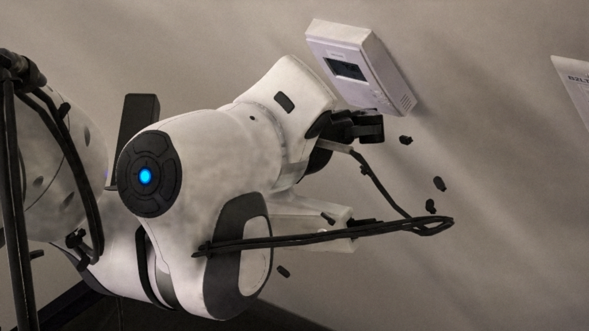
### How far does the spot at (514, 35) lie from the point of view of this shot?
I'd estimate 1.09 meters.

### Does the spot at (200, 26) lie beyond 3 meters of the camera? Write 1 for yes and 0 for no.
0

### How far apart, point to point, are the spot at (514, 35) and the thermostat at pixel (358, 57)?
I'd say 0.21 meters.

